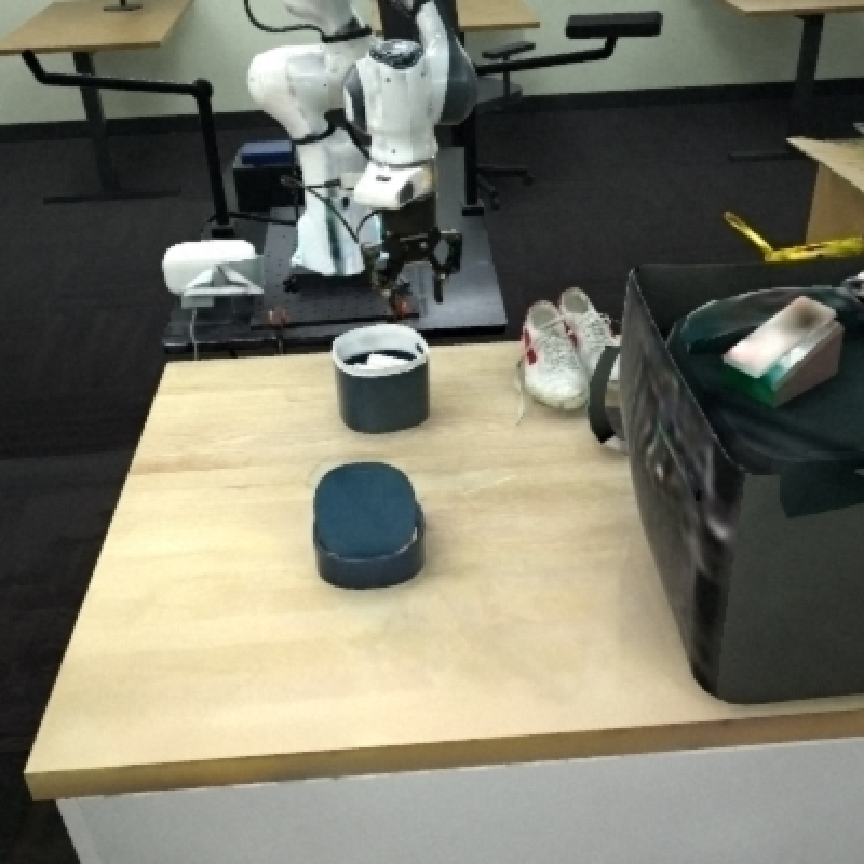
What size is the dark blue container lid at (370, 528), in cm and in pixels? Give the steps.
Physical span ≈ 15.1 cm
Opposite edges: (370, 462), (370, 589)
Span in the image = 589 - 462 = 127 px
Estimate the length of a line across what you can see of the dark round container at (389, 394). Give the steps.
Physical span ≈ 13.0 cm
Opposite edges: (337, 396), (429, 396)
Span in the image = 429 - 337 = 92 px
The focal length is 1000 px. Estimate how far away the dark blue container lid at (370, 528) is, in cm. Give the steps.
Depth = focal length × physical span / span in the image = 1000 × 15.1 / 127 = 118.9 cm
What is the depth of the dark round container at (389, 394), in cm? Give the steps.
Depth = focal length × physical span / span in the image = 1000 × 13.0 / 92 = 141.3 cm
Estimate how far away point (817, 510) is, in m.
0.879
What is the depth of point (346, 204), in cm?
175.9
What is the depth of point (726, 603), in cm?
93.2
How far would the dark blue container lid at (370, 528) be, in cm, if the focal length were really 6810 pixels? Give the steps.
Depth = focal length × physical span / span in the image = 6810 × 15.1 / 127 = 809.7 cm
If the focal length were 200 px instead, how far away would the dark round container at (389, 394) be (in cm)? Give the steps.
Depth = focal length × physical span / span in the image = 200 × 13.0 / 92 = 28.3 cm
